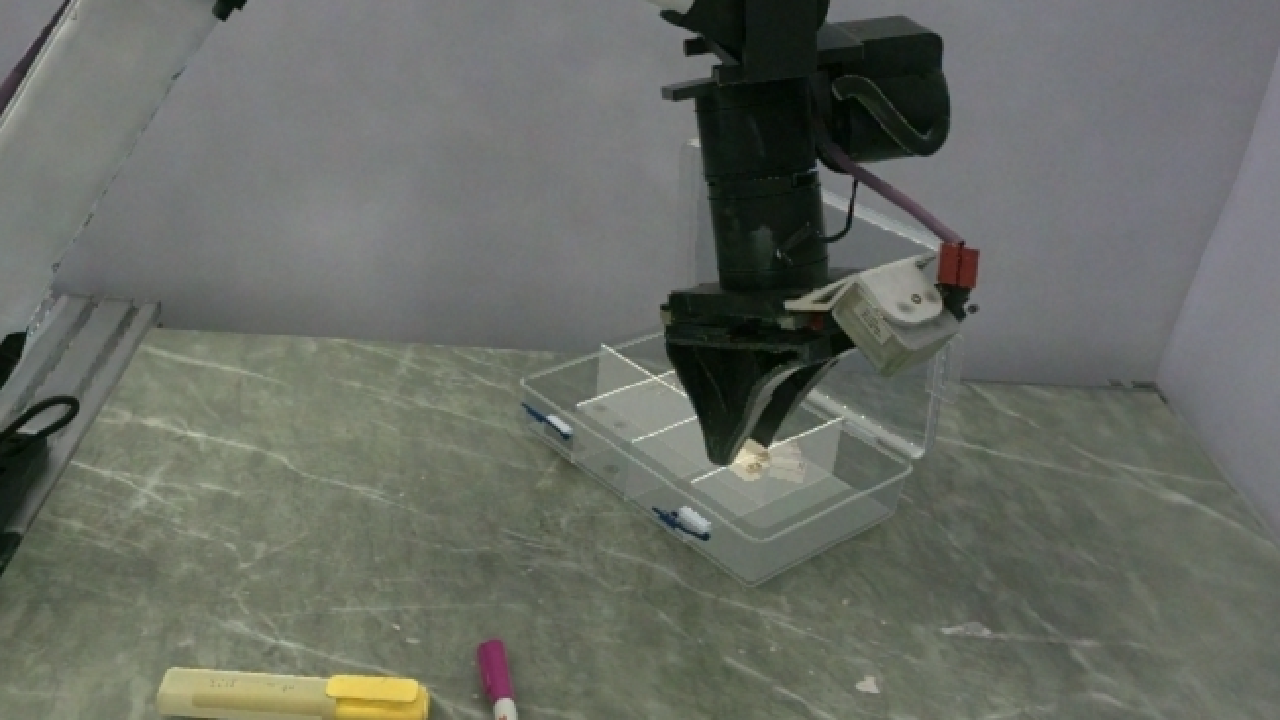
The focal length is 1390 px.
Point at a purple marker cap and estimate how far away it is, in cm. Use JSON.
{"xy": [497, 658], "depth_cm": 65.7}
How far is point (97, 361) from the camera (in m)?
0.914
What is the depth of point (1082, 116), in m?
0.924
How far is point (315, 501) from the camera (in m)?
0.781
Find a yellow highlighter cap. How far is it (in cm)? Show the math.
Position in the image: (368, 709)
Opposite edges: (336, 701), (427, 707)
Apparent size = sqrt((427 - 336)^2 + (707 - 701)^2) = 91 px
Real size: about 4.1 cm
Depth = focal length * real size / apparent size = 1390 * 4.1 / 91 = 62.6 cm
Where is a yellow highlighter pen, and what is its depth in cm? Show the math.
Position in the image: (289, 693)
Opposite edges: (159, 690), (335, 703)
Apparent size = sqrt((335 - 159)^2 + (703 - 690)^2) = 176 px
Real size: about 7.8 cm
Depth = focal length * real size / apparent size = 1390 * 7.8 / 176 = 61.6 cm
